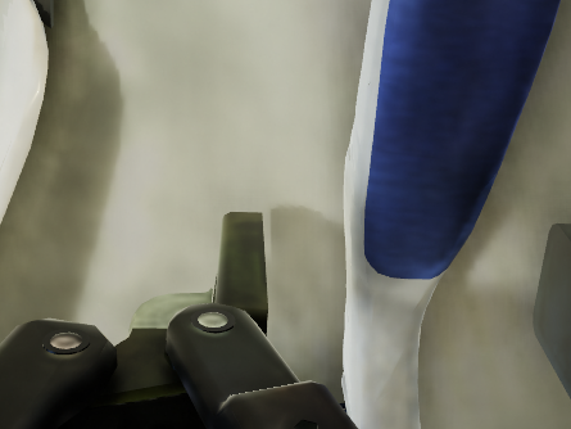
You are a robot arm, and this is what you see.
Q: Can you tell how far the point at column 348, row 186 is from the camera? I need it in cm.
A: roughly 16.0 cm
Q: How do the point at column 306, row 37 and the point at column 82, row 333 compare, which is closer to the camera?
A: the point at column 82, row 333
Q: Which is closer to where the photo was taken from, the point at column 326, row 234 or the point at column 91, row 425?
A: the point at column 91, row 425
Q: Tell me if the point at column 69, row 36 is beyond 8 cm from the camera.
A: yes
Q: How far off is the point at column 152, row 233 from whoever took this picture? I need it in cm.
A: roughly 18.7 cm
